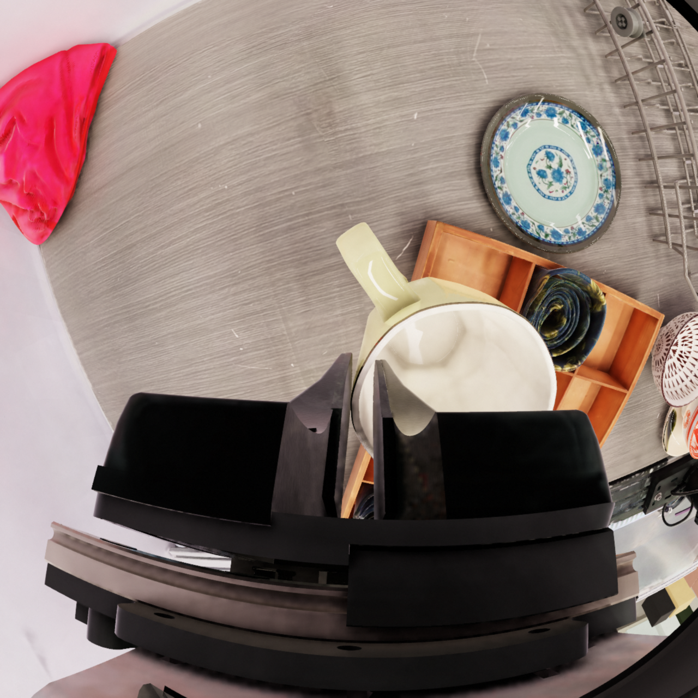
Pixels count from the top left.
Query: how far away is the red cloth near <38, 106> from the camera in this shot
I need it in millimeters. Format: JSON
Result: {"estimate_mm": 216}
Query: Depth of the grey dish rack near <664, 209> from the viewer (millimeters)? Format: JSON
Result: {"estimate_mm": 229}
Query: What's the distance between the red cloth near <38, 106> and the surface at <449, 452> (millimeters)? Format: JSON
Result: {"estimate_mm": 485}
Query: Say how far the grey dish rack near <664, 209> is from the surface at <697, 449>. I need it in millimeters. Format: JSON
Result: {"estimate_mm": 345}
Query: Which one is more distant from the lens: the surface at <516, 378> or the surface at <667, 169>? Format: JSON
Result: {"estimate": "surface at <667, 169>"}
